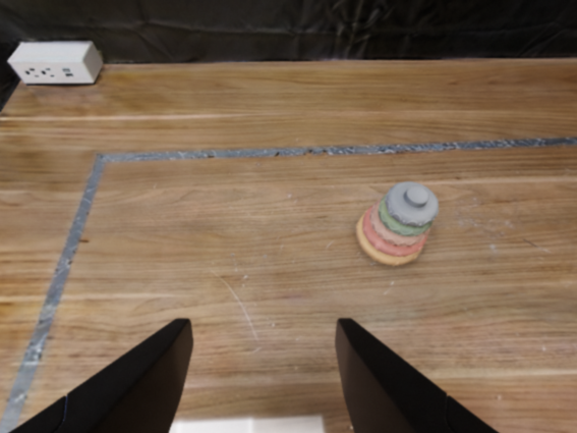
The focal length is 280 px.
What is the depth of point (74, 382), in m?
0.320
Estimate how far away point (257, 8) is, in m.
0.527
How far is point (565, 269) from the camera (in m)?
0.389
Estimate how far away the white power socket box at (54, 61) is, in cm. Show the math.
Actual span ≈ 8.1 cm
Edge pixels: (54, 42), (54, 85)
Span in pixels = 85 - 42 = 43 px
Distance = focal length × actual span / span in pixels = 280 × 8.1 / 43 = 52.7 cm
